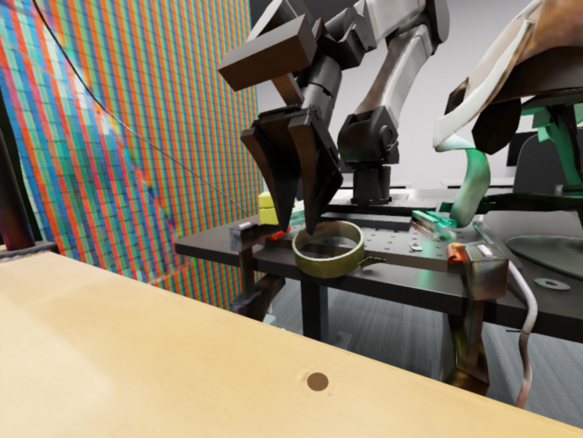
Operator: Would you say the spot at pixel (312, 134) lies more than 100 millimeters from where the camera is?
Options: No | Yes
Robot: Yes
Operator: Tell me how far into the scene the washer located at (565, 287) sits, measured from the camera.
Options: 185 millimeters | 290 millimeters | 454 millimeters
Robot: 185 millimeters
Operator: Figure out whether the curved white shell located at (505, 75) or the tape roll located at (322, 228) is nearer the camera.
Options: the tape roll | the curved white shell
Robot: the curved white shell
Operator: Determine whether the spot at pixel (327, 219) is positioned at a distance of less than 200 millimeters from the camera.
Options: Yes | No
Robot: No
Operator: From where the camera is, is the spot at pixel (349, 294) the more distant one compared to the spot at pixel (372, 24)?
Options: Yes | No
Robot: Yes
